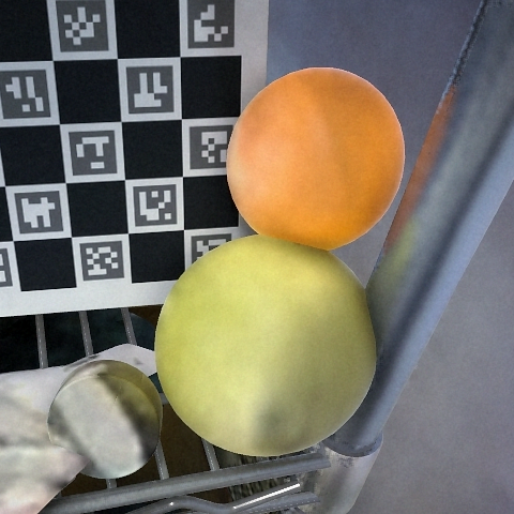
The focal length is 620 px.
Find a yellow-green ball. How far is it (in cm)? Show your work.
Pixel: (301, 374)
Endpoints: (241, 237), (286, 453)
Size in the image = √((286 - 241)² + (453 - 237)²) = 221 px
Actual size ≈ 7.2 cm
Distance from the camera = focal length × actual size / size in the image = 620 × 7.2 / 221 = 20.2 cm
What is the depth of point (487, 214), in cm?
16.9
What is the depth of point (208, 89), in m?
0.21
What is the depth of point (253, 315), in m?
0.19
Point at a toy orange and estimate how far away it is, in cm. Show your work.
Pixel: (332, 154)
Endpoints: (296, 242), (337, 68)
Size in the image = √((337 - 296)² + (242 - 68)²) = 179 px
Actual size ≈ 5.6 cm
Distance from the camera = focal length × actual size / size in the image = 620 × 5.6 / 179 = 19.4 cm
